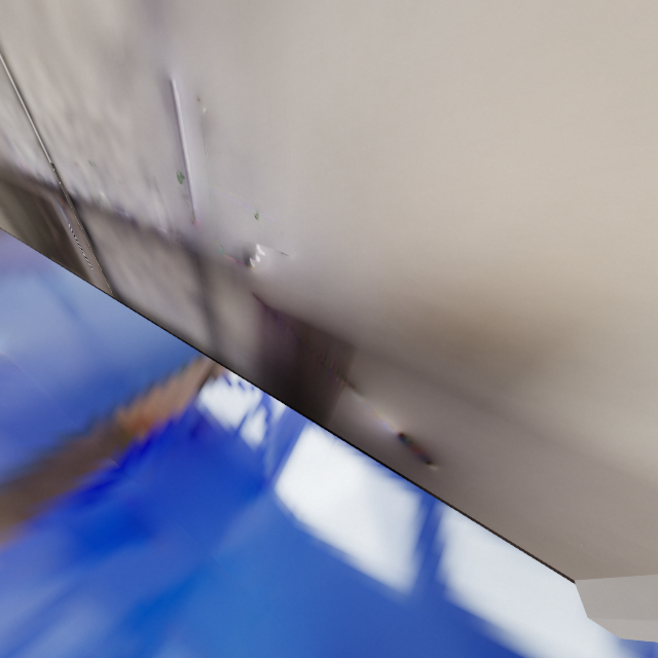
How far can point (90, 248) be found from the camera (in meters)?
1.387

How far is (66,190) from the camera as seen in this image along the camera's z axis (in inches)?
46.43

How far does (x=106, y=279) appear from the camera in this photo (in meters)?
1.512

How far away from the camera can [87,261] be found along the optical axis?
4.954ft

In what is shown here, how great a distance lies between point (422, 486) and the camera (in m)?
0.960

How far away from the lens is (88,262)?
4.971 ft
